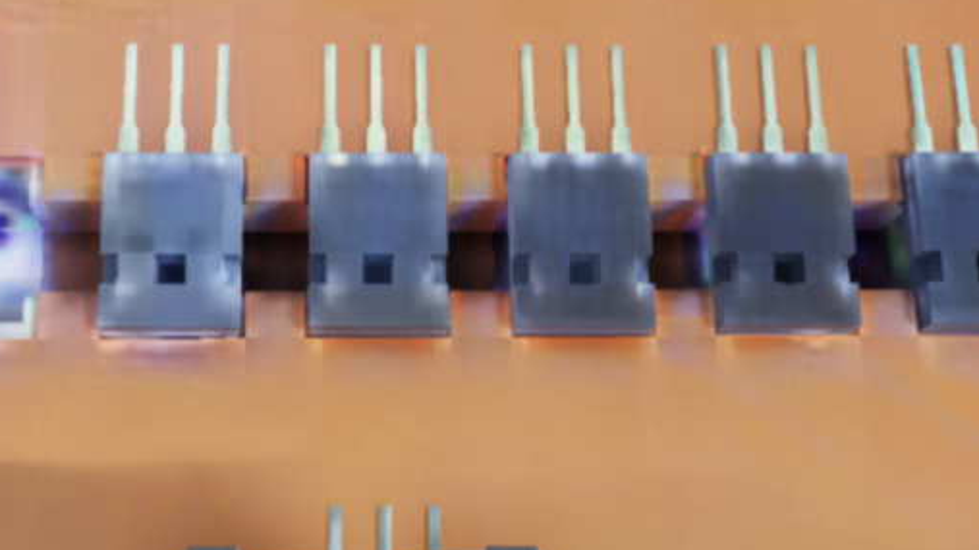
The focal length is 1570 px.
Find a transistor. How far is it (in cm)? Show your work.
Pixel: (560, 222)
Edges: (575, 44), (584, 335)
Span in the image = √((584 − 575)² + (335 − 44)²) = 291 px
Actual span ≈ 3.6 cm
Distance from the camera = focal length × actual span / span in the image = 1570 × 3.6 / 291 = 19.4 cm
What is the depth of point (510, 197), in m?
0.183
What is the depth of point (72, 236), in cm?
19.5
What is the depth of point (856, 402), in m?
0.179
